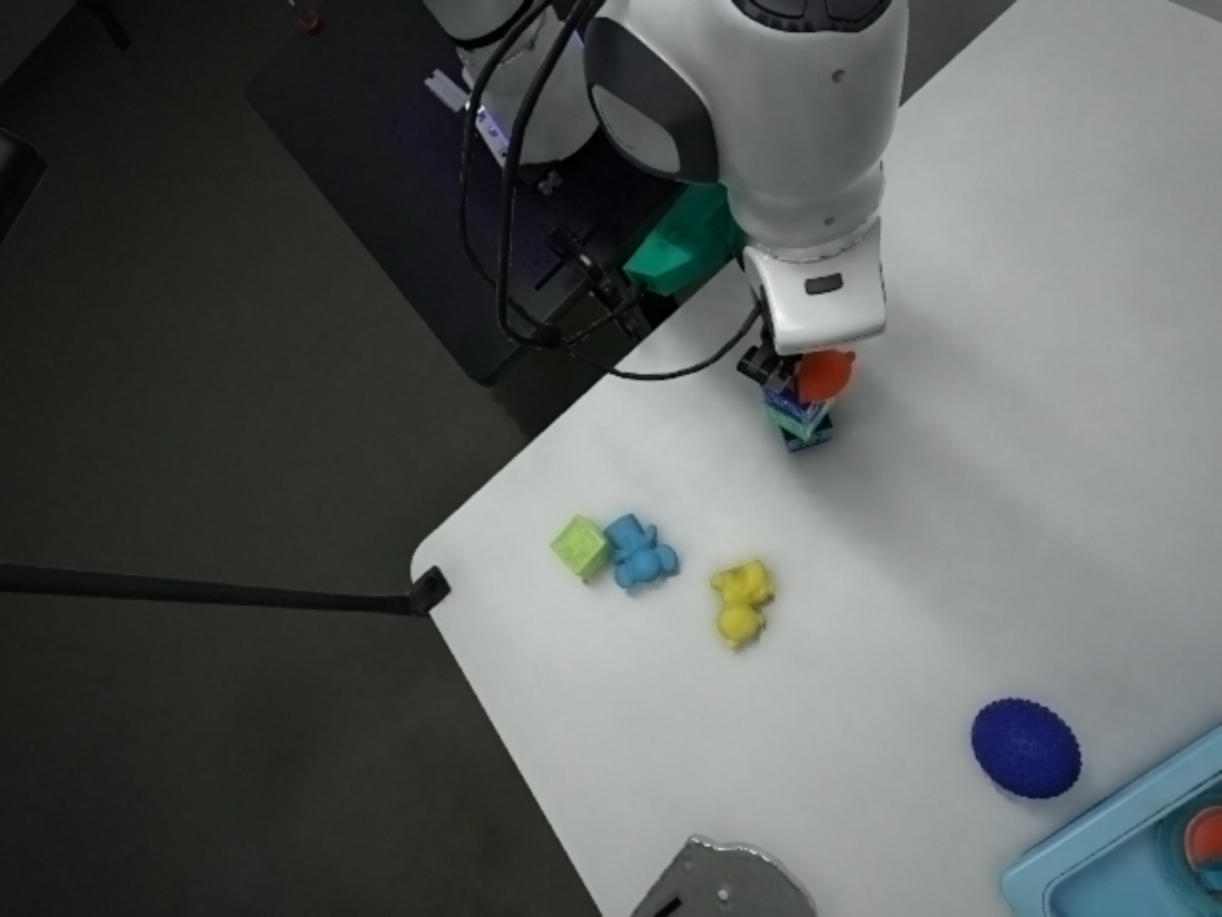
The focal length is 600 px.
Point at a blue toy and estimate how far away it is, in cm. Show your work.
Pixel: (627, 530)
Edge pixels: (620, 518), (652, 582)
Apparent size = sqrt((652 - 620)**2 + (582 - 518)**2) = 72 px
Physical size ~ 8.8 cm
Depth = focal length * physical size / apparent size = 600 * 8.8 / 72 = 73.3 cm
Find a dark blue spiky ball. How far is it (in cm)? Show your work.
Pixel: (1028, 749)
Edge pixels: (993, 781), (1057, 717)
Apparent size = sqrt((1057 - 993)**2 + (781 - 717)**2) = 91 px
Physical size ~ 8.1 cm
Depth = focal length * physical size / apparent size = 600 * 8.1 / 91 = 53.4 cm
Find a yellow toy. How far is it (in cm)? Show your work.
Pixel: (739, 612)
Edge pixels: (731, 569), (754, 632)
Apparent size = sqrt((754 - 731)**2 + (632 - 569)**2) = 67 px
Physical size ~ 7.3 cm
Depth = focal length * physical size / apparent size = 600 * 7.3 / 67 = 65.4 cm
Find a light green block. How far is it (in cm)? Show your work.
Pixel: (575, 551)
Edge pixels: (565, 529), (603, 567)
Apparent size = sqrt((603 - 565)**2 + (567 - 529)**2) = 54 px
Physical size ~ 7.1 cm
Depth = focal length * physical size / apparent size = 600 * 7.1 / 54 = 78.9 cm
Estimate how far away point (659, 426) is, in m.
0.802
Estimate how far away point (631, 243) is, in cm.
76.7
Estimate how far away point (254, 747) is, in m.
1.768
